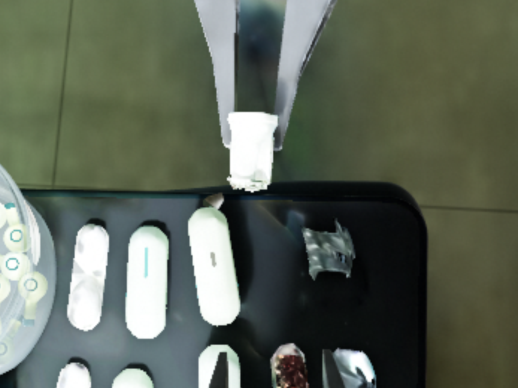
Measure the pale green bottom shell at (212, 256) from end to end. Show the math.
Actual size ≈ 6.1 cm
Opposite edges: (205, 207), (222, 325)
Apparent size = √((222 - 205)² + (325 - 207)²) = 119 px
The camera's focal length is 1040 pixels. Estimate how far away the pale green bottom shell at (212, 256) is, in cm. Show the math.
Distance = focal length × actual size / apparent size = 1040 × 6.1 / 119 = 53.3 cm
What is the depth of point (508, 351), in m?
0.803
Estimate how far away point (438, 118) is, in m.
0.854
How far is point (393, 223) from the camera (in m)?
0.560
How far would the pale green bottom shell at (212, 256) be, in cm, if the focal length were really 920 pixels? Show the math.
Distance = focal length × actual size / apparent size = 920 × 6.1 / 119 = 47.2 cm
